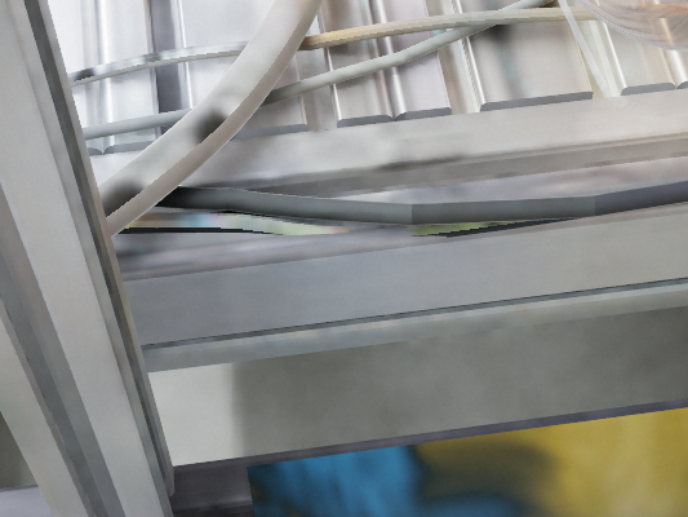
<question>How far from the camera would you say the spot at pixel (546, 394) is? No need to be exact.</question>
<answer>about 115 cm</answer>
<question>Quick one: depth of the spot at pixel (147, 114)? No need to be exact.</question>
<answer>about 36 cm</answer>
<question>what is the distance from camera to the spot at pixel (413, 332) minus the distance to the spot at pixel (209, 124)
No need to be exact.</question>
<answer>about 7 cm</answer>
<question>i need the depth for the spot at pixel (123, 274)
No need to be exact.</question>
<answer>about 34 cm</answer>
